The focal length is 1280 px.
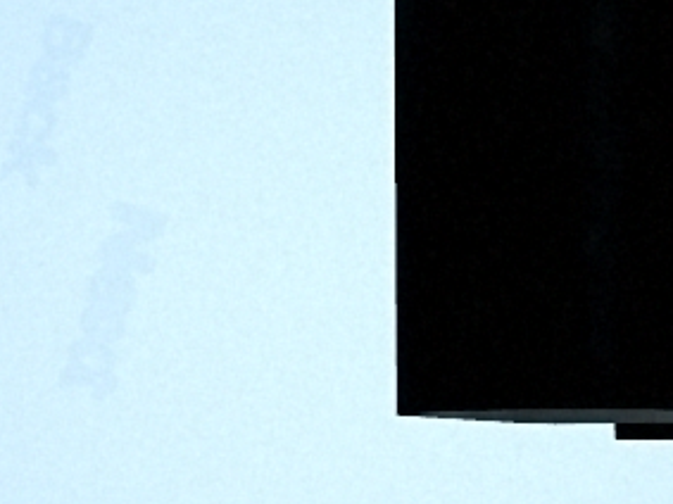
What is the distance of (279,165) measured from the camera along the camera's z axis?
16.3 centimetres

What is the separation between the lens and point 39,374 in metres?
0.152

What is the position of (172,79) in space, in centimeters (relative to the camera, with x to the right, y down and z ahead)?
(-2.0, -2.1, 16.1)

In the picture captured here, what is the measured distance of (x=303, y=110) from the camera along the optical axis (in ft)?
0.539

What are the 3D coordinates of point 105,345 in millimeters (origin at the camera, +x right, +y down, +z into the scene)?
(-27, 11, 155)

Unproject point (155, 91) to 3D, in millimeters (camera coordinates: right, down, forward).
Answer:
(-22, -20, 161)

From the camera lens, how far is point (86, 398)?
153mm

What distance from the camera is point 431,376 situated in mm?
45

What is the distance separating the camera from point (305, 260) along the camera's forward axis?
161 mm

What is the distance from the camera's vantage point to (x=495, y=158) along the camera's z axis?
4.5 centimetres

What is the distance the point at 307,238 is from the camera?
162mm

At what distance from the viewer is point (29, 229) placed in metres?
0.155
